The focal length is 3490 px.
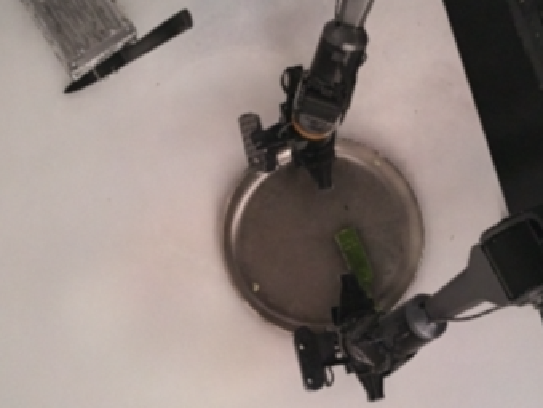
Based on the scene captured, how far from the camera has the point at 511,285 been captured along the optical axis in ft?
13.302

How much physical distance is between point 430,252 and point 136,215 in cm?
38.1

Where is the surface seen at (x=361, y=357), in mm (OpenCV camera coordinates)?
(111, 188, 4288)

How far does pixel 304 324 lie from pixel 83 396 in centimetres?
29.7

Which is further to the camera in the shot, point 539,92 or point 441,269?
point 539,92

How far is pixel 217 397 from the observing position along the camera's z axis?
448.3 cm

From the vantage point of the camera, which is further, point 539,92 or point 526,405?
point 539,92

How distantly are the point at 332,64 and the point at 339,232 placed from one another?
1.132 ft

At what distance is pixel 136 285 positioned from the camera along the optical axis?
14.750 ft

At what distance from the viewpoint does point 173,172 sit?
14.789ft

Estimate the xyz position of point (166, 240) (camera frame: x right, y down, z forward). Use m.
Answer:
(-0.135, 0.047, 4.500)

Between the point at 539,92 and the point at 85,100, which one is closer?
the point at 85,100

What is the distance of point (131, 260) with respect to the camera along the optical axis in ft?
14.759

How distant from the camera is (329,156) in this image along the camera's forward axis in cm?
441.2

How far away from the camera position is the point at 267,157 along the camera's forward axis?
4.364m

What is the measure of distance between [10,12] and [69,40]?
0.086 metres

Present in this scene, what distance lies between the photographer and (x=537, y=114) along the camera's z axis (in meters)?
5.071
